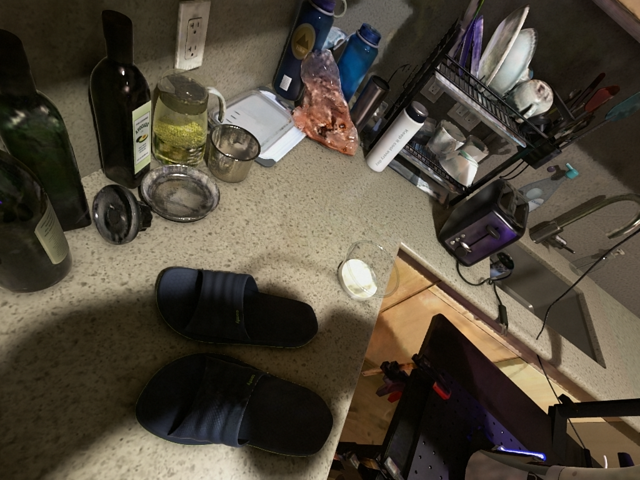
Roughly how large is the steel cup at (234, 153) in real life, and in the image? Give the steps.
True size ≈ 12.3 cm
Endpoints: (233, 183), (235, 125)
Size in the image = √((235 − 233)² + (183 − 125)²) = 58 px
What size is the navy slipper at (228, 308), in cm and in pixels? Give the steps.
True size ≈ 26.3 cm
Endpoints: (156, 301), (316, 317)
Size in the image = √((316 − 156)² + (317 − 301)²) = 161 px
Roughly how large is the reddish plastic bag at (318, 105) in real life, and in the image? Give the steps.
True size ≈ 26.7 cm
Endpoints: (304, 57), (332, 149)
Size in the image = √((332 − 304)² + (149 − 57)²) = 96 px
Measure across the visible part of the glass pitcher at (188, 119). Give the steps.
True size ≈ 16.6 cm
Endpoints: (183, 164), (194, 73)
Size in the image = √((194 − 183)² + (164 − 73)²) = 92 px
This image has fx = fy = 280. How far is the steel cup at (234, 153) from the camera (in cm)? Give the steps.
Depth = focal length × true size / size in the image = 280 × 12.3 / 58 = 59.4 cm
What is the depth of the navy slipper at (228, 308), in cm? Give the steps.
Depth = focal length × true size / size in the image = 280 × 26.3 / 161 = 45.7 cm
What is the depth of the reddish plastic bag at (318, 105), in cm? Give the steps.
Depth = focal length × true size / size in the image = 280 × 26.7 / 96 = 77.9 cm
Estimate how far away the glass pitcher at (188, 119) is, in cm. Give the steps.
Depth = focal length × true size / size in the image = 280 × 16.6 / 92 = 50.5 cm
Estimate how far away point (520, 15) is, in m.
0.70
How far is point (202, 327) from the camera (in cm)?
41.6
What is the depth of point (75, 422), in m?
0.34
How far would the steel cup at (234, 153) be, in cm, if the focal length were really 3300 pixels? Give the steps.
Depth = focal length × true size / size in the image = 3300 × 12.3 / 58 = 699.8 cm
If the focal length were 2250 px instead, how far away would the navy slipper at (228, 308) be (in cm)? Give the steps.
Depth = focal length × true size / size in the image = 2250 × 26.3 / 161 = 367.5 cm
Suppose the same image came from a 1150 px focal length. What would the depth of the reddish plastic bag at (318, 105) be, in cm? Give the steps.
Depth = focal length × true size / size in the image = 1150 × 26.7 / 96 = 319.8 cm
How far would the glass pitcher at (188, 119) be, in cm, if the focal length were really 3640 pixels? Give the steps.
Depth = focal length × true size / size in the image = 3640 × 16.6 / 92 = 656.8 cm
